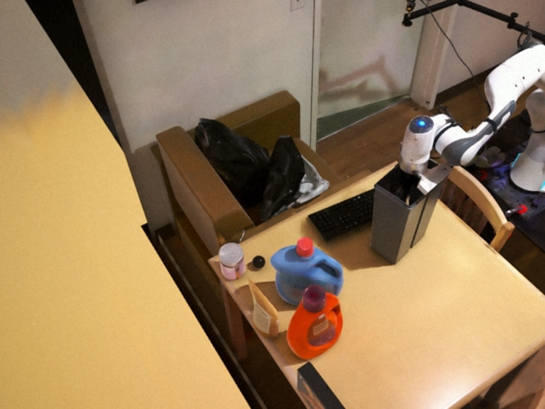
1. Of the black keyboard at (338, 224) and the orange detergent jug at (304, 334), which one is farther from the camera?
the black keyboard
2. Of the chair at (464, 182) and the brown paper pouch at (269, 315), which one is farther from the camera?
the chair
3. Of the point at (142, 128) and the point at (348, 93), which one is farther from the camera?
the point at (348, 93)
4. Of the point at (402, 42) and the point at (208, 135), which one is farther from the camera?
the point at (402, 42)
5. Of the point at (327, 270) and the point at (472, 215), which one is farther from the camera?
the point at (472, 215)
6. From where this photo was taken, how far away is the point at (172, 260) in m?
approximately 2.93 meters
